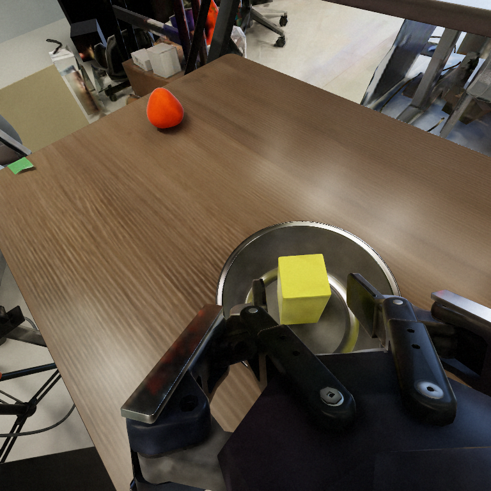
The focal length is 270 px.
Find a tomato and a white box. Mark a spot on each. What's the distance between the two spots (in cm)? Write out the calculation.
Tomato: pixel (162, 100), depth ~ 33.3 cm
White box: pixel (170, 63), depth ~ 138.9 cm
Offset across the image ~ 81.6 cm
Depth offset = 138.9 - 33.3 = 105.6 cm
Straight-line distance = sqrt(offset across the image**2 + depth offset**2) = sqrt(81.6**2 + 105.6**2) = 133.5 cm
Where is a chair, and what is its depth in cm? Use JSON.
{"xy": [482, 75], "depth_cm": 76.0}
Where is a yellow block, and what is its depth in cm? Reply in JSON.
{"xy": [293, 289], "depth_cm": 16.4}
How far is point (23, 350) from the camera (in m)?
0.931
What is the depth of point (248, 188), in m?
0.298
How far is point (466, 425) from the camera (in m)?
0.065
